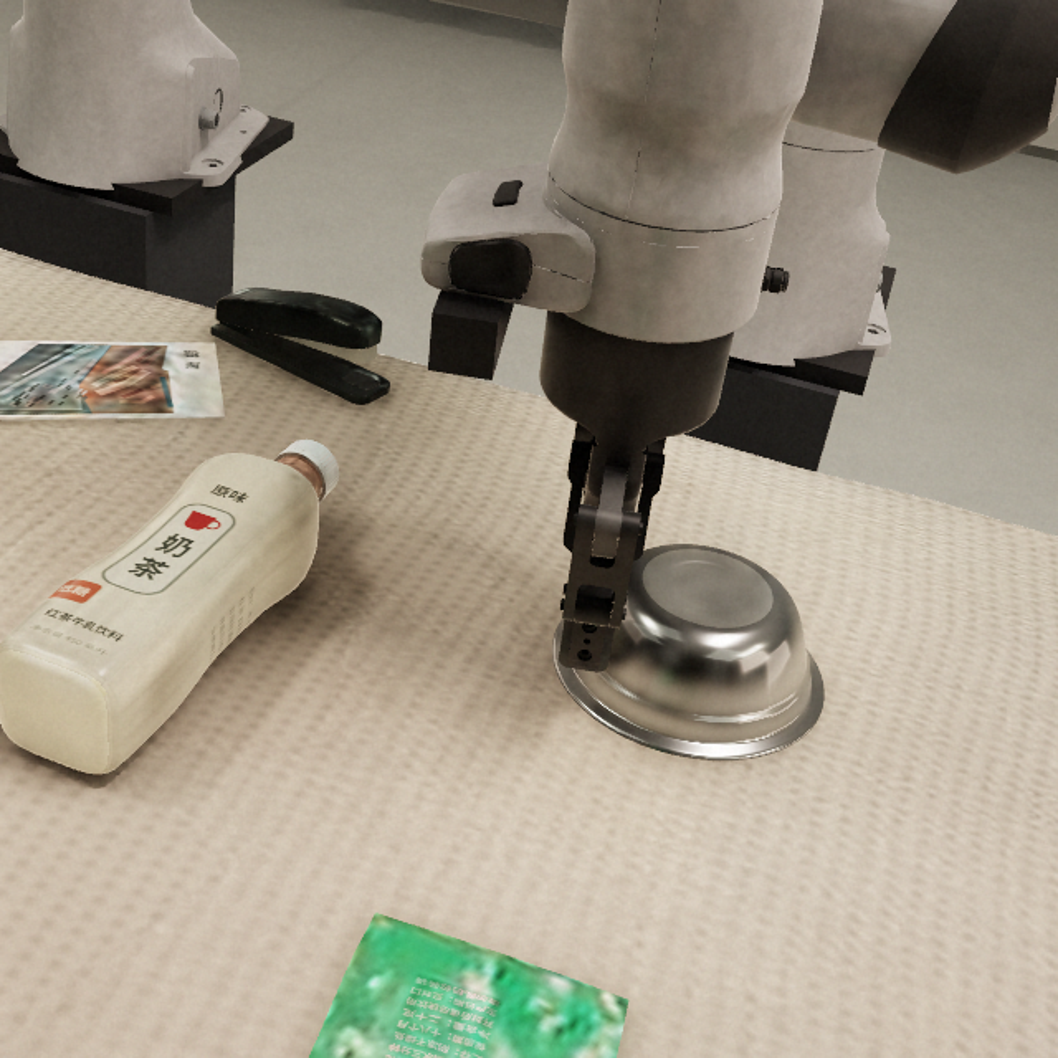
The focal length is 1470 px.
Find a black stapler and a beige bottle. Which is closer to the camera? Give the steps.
Black stapler: pixel (305, 331), depth ≈ 85.5 cm
Beige bottle: pixel (57, 662), depth ≈ 55.3 cm
Depths: 55.3 < 85.5
Closer: beige bottle
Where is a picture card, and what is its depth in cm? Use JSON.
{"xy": [78, 369], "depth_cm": 84.3}
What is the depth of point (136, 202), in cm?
105.2
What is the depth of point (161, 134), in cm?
105.3
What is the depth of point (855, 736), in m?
0.67
